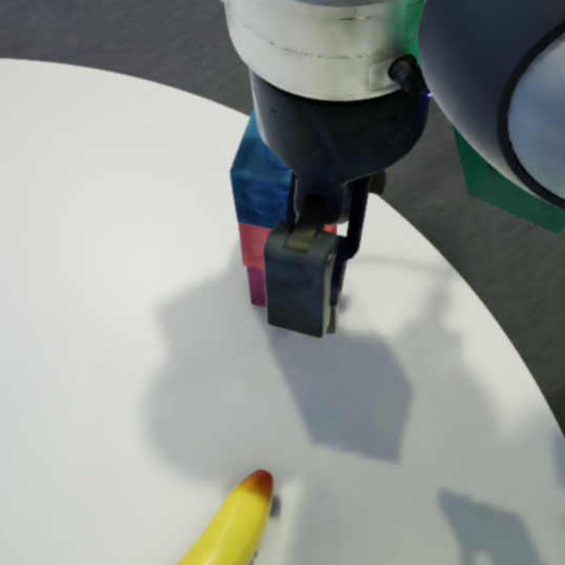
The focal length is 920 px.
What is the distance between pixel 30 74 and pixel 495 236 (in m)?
0.98

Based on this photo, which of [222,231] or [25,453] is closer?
[25,453]

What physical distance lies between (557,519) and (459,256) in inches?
39.28

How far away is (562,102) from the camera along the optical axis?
7.21 inches

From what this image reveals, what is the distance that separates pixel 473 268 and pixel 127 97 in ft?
2.94

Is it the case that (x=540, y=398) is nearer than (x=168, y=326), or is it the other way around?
(x=540, y=398)

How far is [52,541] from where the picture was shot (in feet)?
1.97

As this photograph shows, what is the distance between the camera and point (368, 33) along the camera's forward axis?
299mm

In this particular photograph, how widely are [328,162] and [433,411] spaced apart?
31.2 cm

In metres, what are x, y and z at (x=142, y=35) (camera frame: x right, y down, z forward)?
(-0.283, -0.499, 1.858)

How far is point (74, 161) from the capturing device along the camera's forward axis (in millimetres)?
758

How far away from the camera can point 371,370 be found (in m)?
0.65

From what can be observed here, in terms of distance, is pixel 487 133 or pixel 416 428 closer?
pixel 487 133

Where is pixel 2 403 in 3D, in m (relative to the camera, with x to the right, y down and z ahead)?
(-0.194, 0.084, 0.650)

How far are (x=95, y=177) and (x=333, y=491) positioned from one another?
12.65 inches

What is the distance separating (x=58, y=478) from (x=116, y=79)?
35.6 centimetres

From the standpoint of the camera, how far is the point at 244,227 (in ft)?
1.95

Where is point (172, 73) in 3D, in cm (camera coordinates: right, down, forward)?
(-21.6, -41.1, 180.2)

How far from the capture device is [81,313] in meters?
0.68

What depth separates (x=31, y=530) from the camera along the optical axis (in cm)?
60.4

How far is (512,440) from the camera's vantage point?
62.0cm

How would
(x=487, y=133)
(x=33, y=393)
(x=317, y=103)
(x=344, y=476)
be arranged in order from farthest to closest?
1. (x=33, y=393)
2. (x=344, y=476)
3. (x=317, y=103)
4. (x=487, y=133)

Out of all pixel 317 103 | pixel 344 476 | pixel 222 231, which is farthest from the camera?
pixel 222 231
